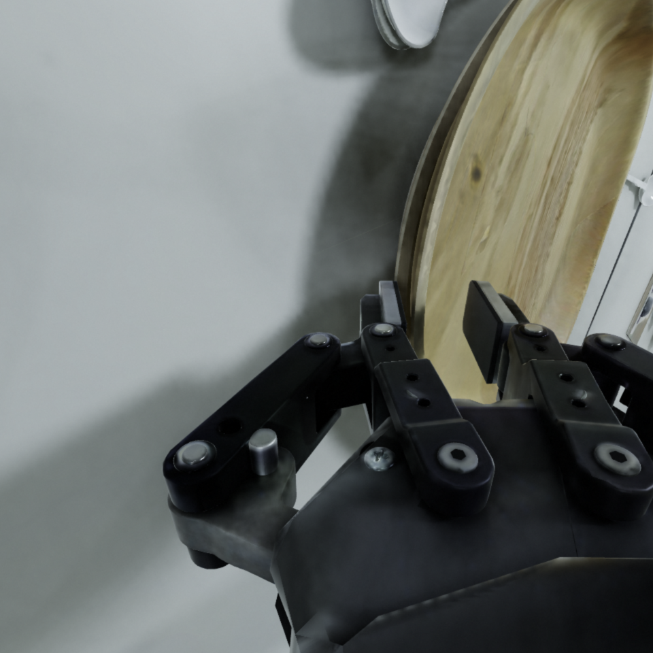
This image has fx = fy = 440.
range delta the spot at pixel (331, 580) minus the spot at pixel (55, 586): -0.071m
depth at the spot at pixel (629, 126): 0.279m
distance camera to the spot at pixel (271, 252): 0.149m
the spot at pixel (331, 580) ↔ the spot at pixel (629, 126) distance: 0.337m
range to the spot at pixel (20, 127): 0.093m
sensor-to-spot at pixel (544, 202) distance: 0.259m
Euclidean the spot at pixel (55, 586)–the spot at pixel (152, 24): 0.155m
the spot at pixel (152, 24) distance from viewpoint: 0.103m
